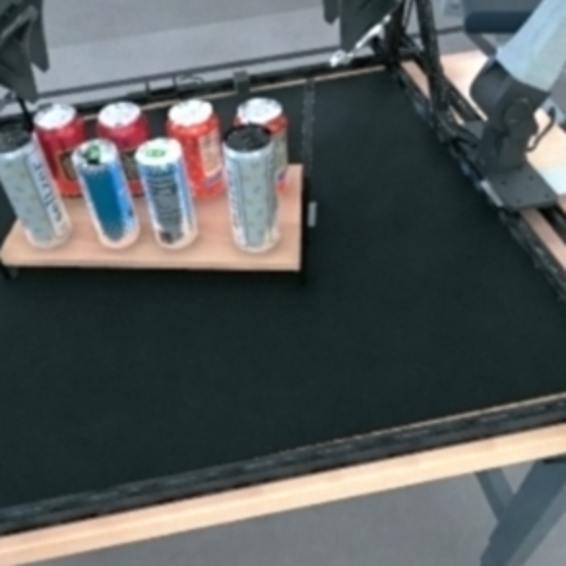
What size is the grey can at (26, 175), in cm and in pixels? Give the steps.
True size: about 15.9 cm
Opposite edges: (4, 128), (58, 243)
Size in the image = sqrt((58 - 4)^2 + (243 - 128)^2) = 127 px
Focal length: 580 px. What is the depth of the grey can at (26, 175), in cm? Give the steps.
Depth = focal length * true size / size in the image = 580 * 15.9 / 127 = 72.6 cm
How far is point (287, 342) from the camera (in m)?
0.674
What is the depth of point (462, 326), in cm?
66.8
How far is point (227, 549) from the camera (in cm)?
130.4
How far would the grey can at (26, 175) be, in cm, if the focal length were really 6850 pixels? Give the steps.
Depth = focal length * true size / size in the image = 6850 * 15.9 / 127 = 857.6 cm
